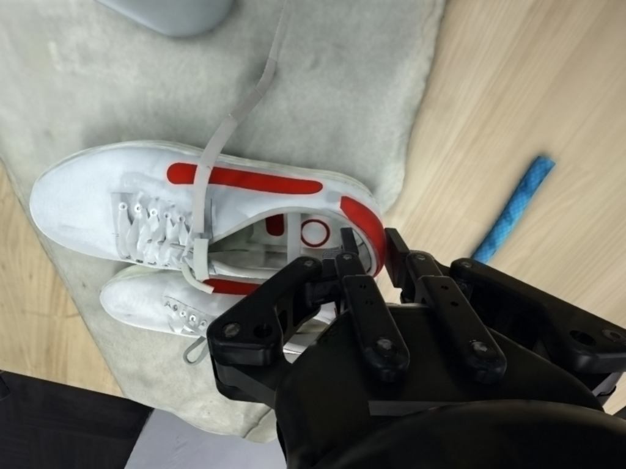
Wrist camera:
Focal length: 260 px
The distance from the surface at 255,430 to the white red shoe seen at 200,198 is 34.8 cm.
From the viewpoint of this photo, the white red shoe seen at 200,198 is 14.0 cm away.
The distance between the lens and the surface at 416,204 is 23.6 cm.
